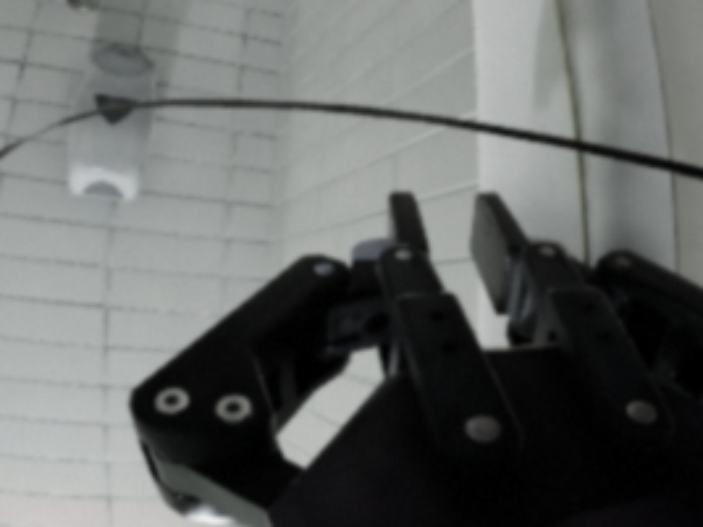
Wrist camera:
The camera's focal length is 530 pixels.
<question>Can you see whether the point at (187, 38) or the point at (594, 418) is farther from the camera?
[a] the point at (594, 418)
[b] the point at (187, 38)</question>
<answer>[b] the point at (187, 38)</answer>
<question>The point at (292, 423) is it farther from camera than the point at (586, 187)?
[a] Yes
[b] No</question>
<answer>[a] Yes</answer>
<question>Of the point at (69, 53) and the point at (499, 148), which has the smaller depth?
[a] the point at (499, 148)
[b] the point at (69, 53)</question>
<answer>[a] the point at (499, 148)</answer>
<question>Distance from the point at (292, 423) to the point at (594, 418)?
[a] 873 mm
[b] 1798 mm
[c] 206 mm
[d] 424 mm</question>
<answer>[a] 873 mm</answer>
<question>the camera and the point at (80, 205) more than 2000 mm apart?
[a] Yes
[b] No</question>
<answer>[b] No</answer>
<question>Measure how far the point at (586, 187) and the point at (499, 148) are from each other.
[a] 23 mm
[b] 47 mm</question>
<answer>[b] 47 mm</answer>
